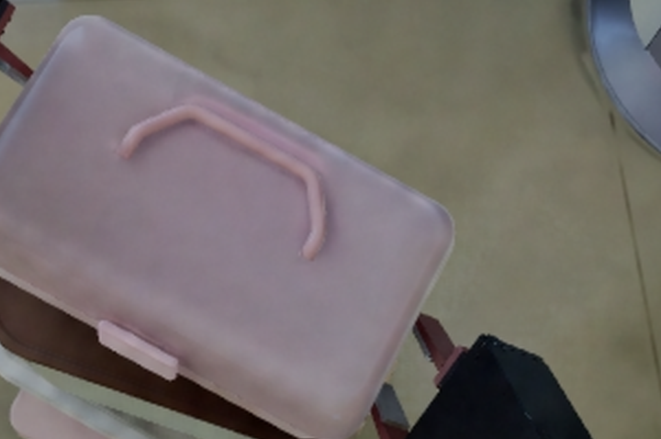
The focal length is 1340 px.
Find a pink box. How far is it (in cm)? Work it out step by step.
Position in the image: (216, 203)
Edge pixels: (0, 123), (401, 346)
Apparent size = sqrt((401 - 0)^2 + (346 - 123)^2) = 459 px
Actual size: about 24.5 cm
Depth = focal length * actual size / apparent size = 1340 * 24.5 / 459 = 71.5 cm
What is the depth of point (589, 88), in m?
1.474
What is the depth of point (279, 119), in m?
0.747
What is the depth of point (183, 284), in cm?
70.7
